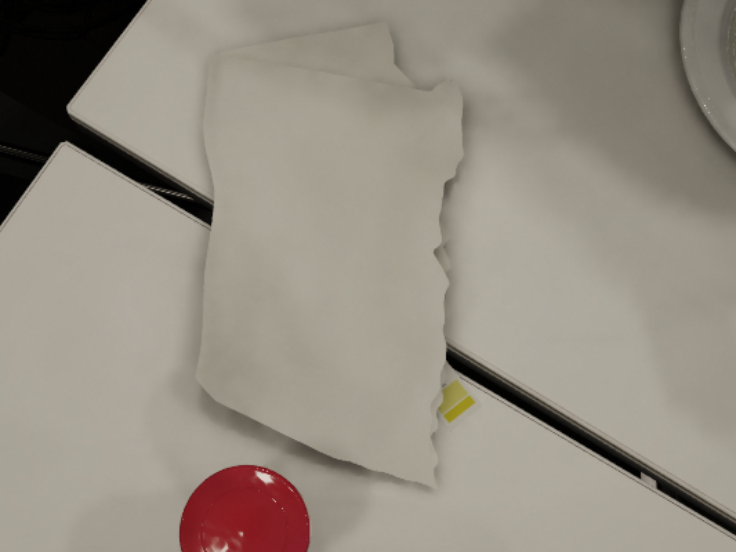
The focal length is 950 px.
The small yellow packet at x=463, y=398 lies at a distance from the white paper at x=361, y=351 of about 2.3 inches.
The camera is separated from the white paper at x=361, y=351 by 19.4 inches.
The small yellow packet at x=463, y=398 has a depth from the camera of 19.6 inches.
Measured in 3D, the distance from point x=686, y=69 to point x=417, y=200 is 6.9 inches.
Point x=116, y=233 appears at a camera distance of 20.1 inches.
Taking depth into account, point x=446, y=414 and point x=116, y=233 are 7.9 inches apart.
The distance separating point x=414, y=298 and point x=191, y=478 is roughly 5.8 inches.
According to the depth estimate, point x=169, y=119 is 20.8 inches from the camera.
